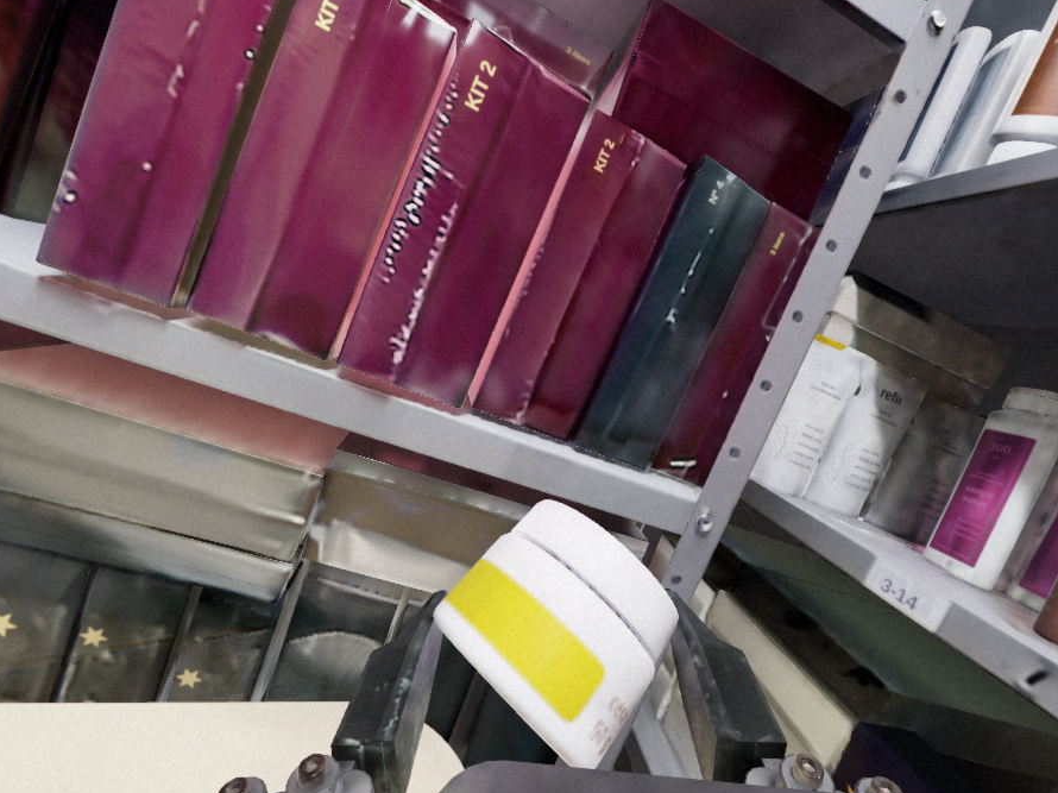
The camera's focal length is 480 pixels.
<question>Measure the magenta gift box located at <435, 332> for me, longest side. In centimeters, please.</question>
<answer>20.6 cm.</answer>
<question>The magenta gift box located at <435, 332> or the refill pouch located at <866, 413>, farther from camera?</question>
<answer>I think the refill pouch.</answer>
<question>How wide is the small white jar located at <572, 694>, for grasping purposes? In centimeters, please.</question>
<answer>About 3.4 cm, judging by the image.</answer>
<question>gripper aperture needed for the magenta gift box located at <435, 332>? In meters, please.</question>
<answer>It measures about 0.080 m.</answer>
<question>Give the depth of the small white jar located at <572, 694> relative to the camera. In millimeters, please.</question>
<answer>The small white jar located at <572, 694> sits about 117 mm away.</answer>
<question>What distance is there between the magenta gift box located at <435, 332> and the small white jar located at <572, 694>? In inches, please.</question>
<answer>It's about 8.6 in.</answer>
